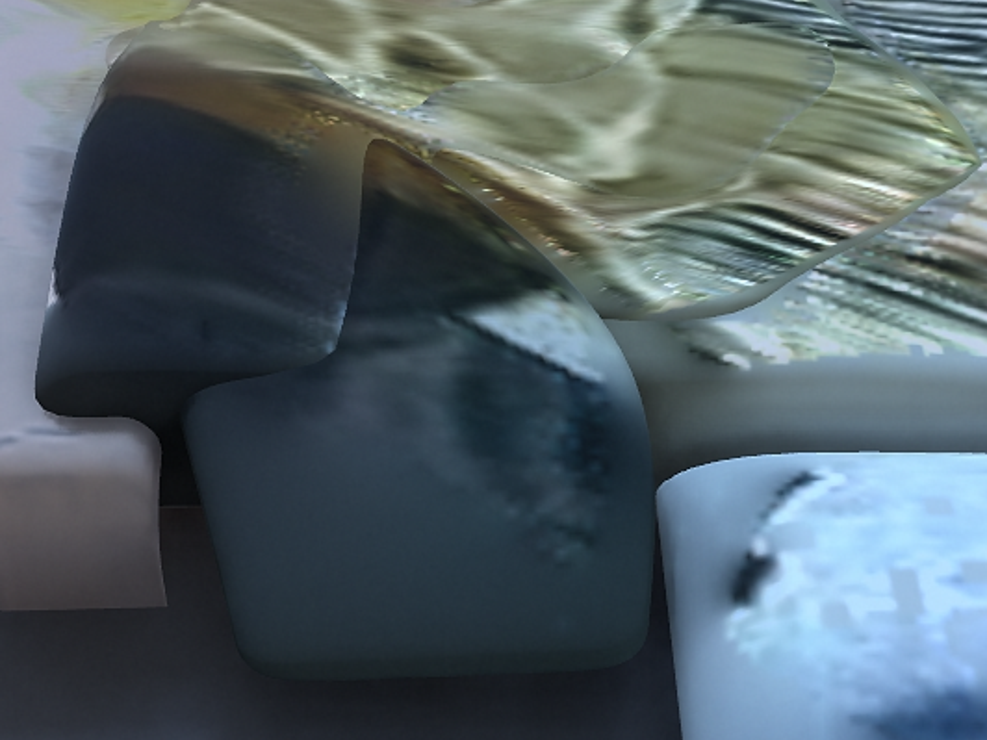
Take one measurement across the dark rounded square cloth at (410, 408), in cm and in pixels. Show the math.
Physical span: about 13.7 cm
Edge pixels: (180, 417), (641, 399)
Span in the image = sqrt((641 - 180)^2 + (417 - 399)^2) = 461 px
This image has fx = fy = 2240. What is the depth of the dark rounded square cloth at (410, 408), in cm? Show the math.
Depth = focal length * physical span / span in the image = 2240 * 13.7 / 461 = 66.6 cm
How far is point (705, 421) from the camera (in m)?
0.692
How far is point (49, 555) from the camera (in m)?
0.662
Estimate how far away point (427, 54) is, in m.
0.800
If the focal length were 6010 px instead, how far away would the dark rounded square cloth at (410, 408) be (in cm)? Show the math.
Depth = focal length * physical span / span in the image = 6010 * 13.7 / 461 = 178.6 cm
